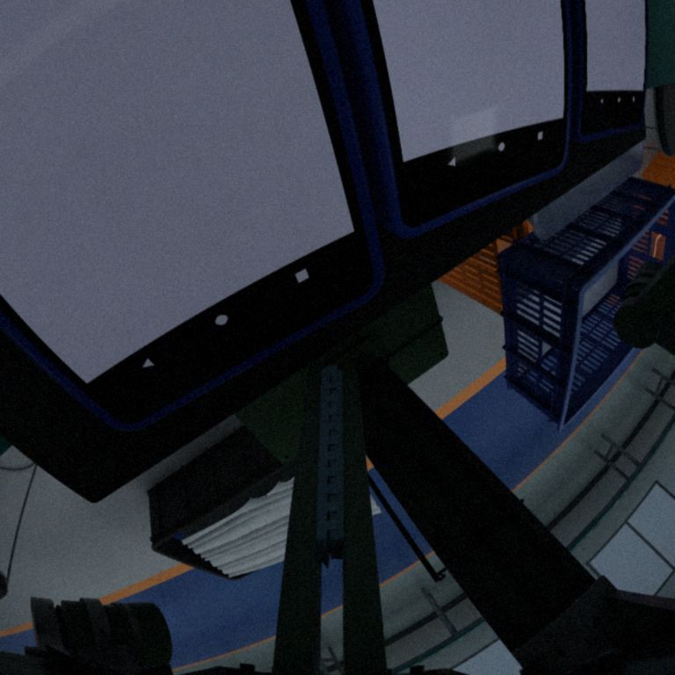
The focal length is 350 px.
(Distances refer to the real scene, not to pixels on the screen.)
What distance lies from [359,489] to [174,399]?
0.048m

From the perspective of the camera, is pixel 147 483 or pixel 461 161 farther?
pixel 147 483

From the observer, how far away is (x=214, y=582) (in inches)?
56.38

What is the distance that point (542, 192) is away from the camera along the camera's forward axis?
118mm

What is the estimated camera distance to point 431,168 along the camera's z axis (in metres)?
0.075

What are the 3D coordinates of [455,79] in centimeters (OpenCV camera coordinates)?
(2.7, -5.9, 6.2)

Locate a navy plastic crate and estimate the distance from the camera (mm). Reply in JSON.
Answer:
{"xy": [590, 261], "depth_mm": 468}

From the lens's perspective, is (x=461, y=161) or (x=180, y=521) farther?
(x=180, y=521)

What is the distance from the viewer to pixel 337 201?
0.222 feet

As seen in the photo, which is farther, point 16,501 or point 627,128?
point 16,501

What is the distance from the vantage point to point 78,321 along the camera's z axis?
0.180 ft

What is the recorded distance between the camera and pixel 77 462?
0.089m

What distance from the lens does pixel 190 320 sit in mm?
68

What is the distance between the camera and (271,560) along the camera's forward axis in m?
1.043

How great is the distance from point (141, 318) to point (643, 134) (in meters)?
0.273

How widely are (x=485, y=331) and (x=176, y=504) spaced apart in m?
1.277

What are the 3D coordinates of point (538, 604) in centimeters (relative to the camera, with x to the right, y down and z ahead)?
(26.4, 35.0, 31.4)
